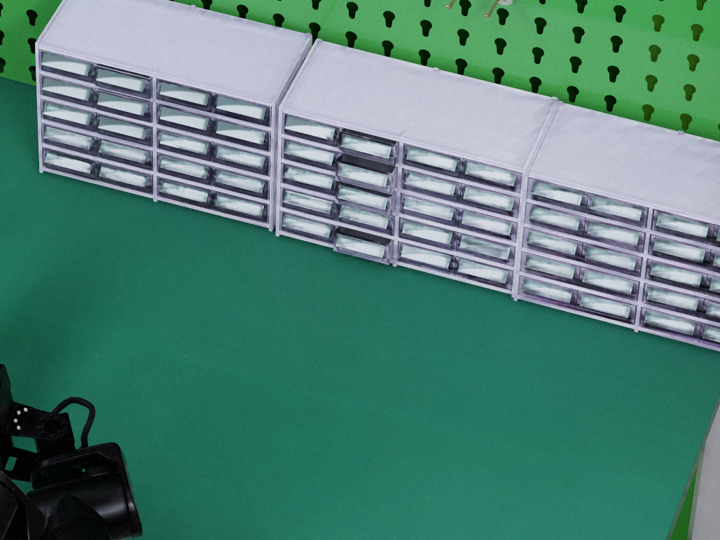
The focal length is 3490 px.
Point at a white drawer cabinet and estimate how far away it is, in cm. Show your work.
Pixel: (125, 64)
Edge pixels: (140, 195), (186, 4)
Span in pixels = sqrt((186 - 140)^2 + (195 - 4)^2) = 196 px
Actual span: about 26.2 cm
Distance = focal length * actual span / span in pixels = 3490 * 26.2 / 196 = 466.5 cm
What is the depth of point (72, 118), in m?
4.544
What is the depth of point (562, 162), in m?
4.367
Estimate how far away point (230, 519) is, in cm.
418.9
